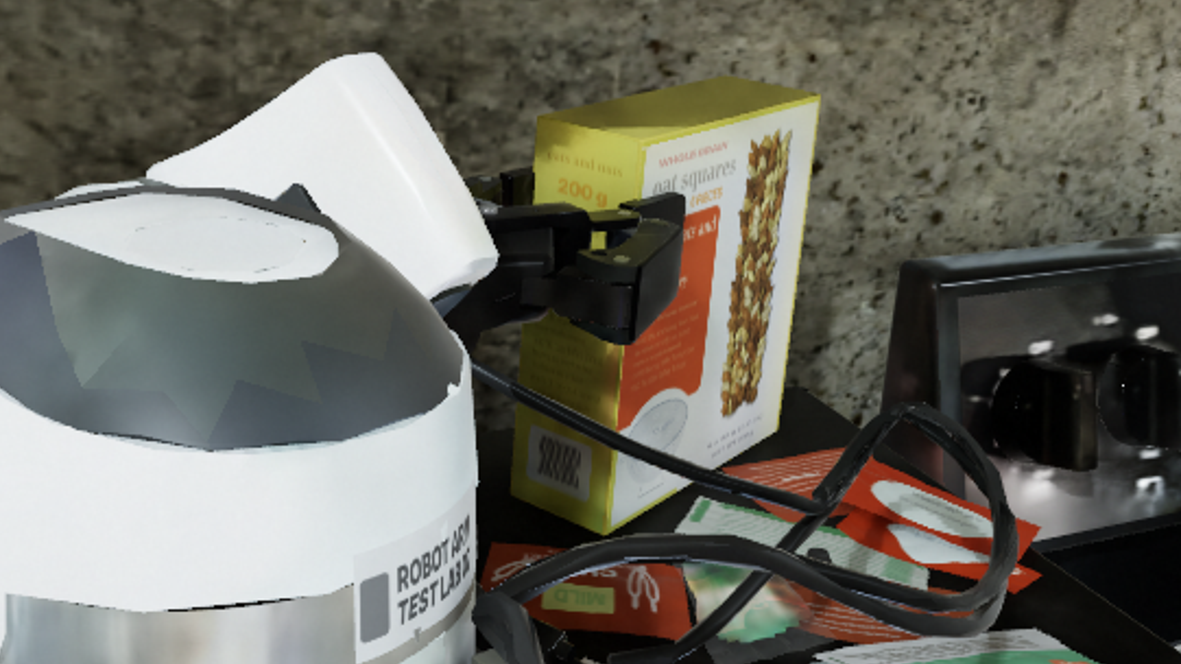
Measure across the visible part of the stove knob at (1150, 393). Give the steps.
True size ≈ 5.2 cm
Edges: (1150, 345), (1150, 447)
Apparent size = 447 - 345 = 102 px
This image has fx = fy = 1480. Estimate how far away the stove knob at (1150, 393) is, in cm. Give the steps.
Distance = focal length * true size / apparent size = 1480 * 5.2 / 102 = 75.5 cm
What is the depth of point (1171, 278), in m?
0.793
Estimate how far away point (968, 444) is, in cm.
46.1
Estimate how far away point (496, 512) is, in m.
0.578
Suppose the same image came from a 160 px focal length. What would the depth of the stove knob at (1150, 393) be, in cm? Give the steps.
Distance = focal length * true size / apparent size = 160 * 5.2 / 102 = 8.2 cm
